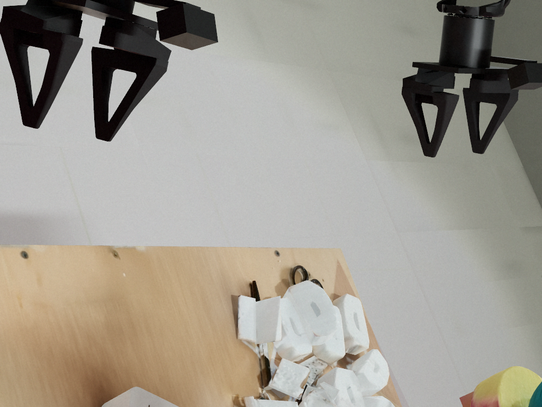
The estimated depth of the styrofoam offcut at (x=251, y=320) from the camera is 1.38 m.
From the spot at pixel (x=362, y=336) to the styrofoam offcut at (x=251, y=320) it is 0.18 m.
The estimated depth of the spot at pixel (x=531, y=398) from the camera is 0.94 m.
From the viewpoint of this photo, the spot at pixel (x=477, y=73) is 1.35 m away.
